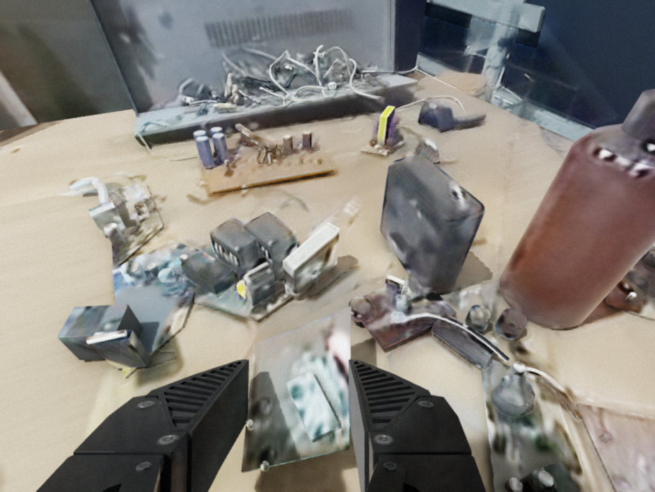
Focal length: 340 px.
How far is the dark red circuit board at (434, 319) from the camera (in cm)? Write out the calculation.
Real size: about 9.3 cm
Endpoints: (349, 302), (484, 329)
Size in the image = sqrt((484 - 349)^2 + (329 - 302)^2) = 138 px
Distance from the camera = focal length * real size / size in the image = 340 * 9.3 / 138 = 22.9 cm
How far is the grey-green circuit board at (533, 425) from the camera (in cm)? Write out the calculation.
Real size: about 4.6 cm
Endpoints: (487, 429), (566, 423)
Size in the image = sqrt((566 - 487)^2 + (429 - 423)^2) = 79 px
Distance from the camera = focal length * real size / size in the image = 340 * 4.6 / 79 = 19.8 cm
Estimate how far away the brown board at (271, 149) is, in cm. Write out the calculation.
Real size: about 13.2 cm
Endpoints: (202, 162), (311, 142)
Size in the image = sqrt((311 - 202)^2 + (162 - 142)^2) = 111 px
Distance from the camera = focal length * real size / size in the image = 340 * 13.2 / 111 = 40.4 cm
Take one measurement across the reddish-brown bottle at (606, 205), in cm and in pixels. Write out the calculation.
Real size: about 12.7 cm
Endpoints: (540, 325), (642, 141)
Size in the image = sqrt((642 - 540)^2 + (325 - 141)^2) = 210 px
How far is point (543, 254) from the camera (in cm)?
21.2
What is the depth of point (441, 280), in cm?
24.6
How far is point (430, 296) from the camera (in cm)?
24.8
